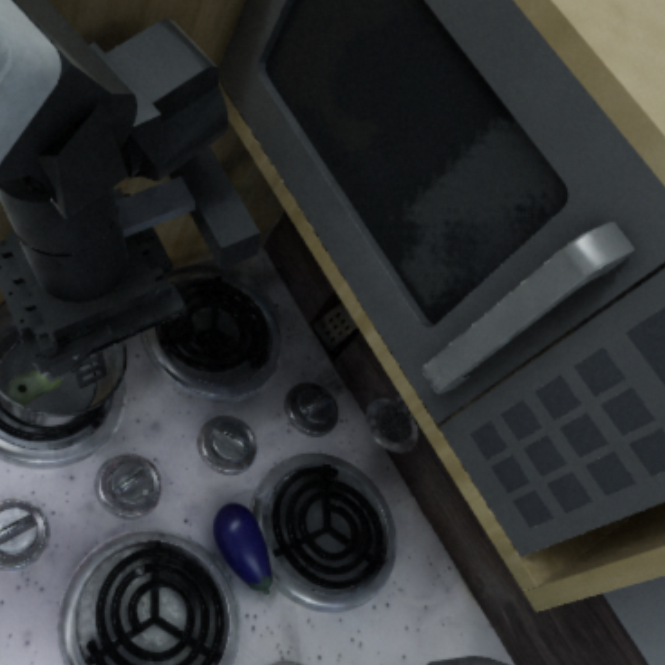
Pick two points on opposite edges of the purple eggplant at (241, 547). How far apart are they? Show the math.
Actual size: about 6.8 cm
Edges: (227, 504), (256, 590)
Size in pixels = sqrt((256 - 227)^2 + (590 - 504)^2) = 91 px
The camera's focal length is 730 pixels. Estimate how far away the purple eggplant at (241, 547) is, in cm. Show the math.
Distance from the camera = focal length * actual size / size in pixels = 730 * 6.8 / 91 = 54.5 cm
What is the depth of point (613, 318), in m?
0.300
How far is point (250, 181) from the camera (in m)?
0.620
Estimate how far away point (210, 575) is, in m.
0.547
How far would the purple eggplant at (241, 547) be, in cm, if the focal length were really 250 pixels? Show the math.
Distance from the camera = focal length * actual size / size in pixels = 250 * 6.8 / 91 = 18.7 cm
